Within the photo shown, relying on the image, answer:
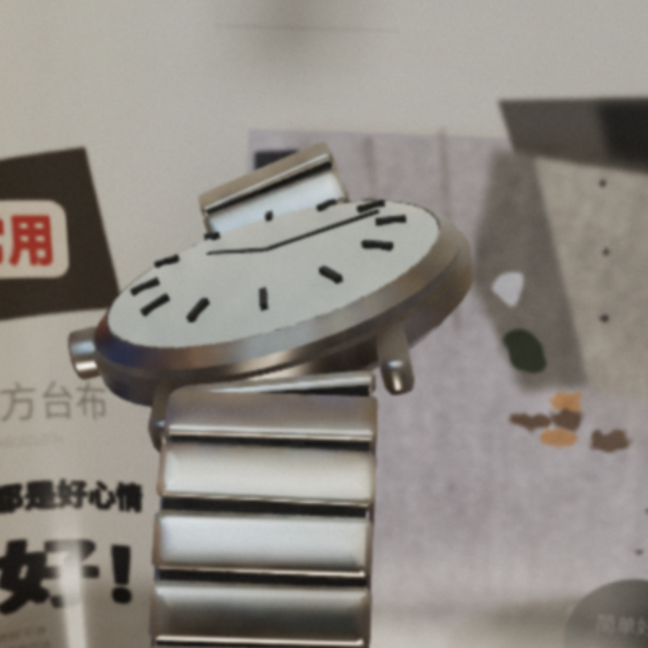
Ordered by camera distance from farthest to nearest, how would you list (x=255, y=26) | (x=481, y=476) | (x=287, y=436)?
(x=481, y=476), (x=255, y=26), (x=287, y=436)

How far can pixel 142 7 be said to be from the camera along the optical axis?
7.70 inches

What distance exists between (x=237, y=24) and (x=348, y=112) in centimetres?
2.0

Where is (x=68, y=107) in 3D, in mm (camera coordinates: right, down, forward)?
(-38, -32, 202)

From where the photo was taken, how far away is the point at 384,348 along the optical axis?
0.099 meters

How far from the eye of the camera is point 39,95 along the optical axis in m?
0.201

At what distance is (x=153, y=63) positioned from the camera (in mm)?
198

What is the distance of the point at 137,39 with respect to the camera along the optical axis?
19.7 centimetres

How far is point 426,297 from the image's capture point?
10.6 centimetres

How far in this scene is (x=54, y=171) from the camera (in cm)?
20.5

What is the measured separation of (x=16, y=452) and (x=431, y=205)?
7.7cm

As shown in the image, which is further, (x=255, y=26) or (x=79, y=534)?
(x=79, y=534)

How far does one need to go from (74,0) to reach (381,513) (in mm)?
92

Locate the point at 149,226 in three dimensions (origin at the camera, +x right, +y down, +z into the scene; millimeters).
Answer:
(-27, -15, 207)

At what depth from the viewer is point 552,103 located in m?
0.196

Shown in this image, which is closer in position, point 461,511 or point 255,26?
point 255,26

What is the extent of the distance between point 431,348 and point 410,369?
0.114 metres
